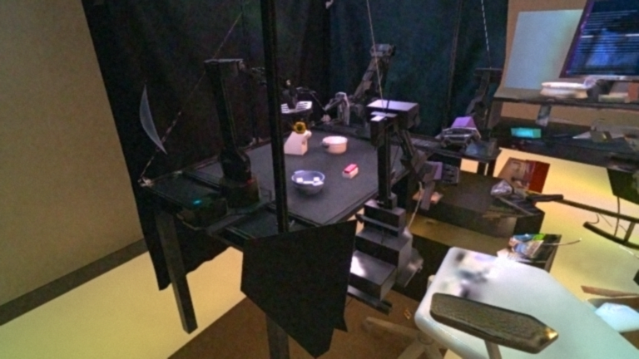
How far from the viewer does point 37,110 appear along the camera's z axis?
5.111 feet

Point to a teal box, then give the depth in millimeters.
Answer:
(518, 131), 1762 millimeters

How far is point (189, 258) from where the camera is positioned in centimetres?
155.0

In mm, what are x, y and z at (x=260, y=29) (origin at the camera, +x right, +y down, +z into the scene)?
(-276, -708, 1560)

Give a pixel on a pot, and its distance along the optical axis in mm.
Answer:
(300,189), 1175 mm

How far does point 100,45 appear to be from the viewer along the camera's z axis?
3.477 ft

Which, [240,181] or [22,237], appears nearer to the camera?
[240,181]

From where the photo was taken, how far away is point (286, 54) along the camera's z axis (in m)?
1.733

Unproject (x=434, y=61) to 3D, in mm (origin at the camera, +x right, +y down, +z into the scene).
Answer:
(564, -577, 1621)

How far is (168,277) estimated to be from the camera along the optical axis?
149.5cm

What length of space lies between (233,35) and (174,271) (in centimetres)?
105.3

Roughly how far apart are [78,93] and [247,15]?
964 millimetres

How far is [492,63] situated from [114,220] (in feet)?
7.281

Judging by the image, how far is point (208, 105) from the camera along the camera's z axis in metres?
1.428

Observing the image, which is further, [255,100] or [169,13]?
[255,100]

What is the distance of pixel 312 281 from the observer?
2.281 ft

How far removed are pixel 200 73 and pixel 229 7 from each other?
12.20 inches

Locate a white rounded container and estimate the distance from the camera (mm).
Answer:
[566,92], 1581 mm

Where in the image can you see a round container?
[329, 145]

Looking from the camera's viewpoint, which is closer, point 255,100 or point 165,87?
point 165,87

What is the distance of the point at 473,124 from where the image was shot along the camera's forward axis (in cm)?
113.4
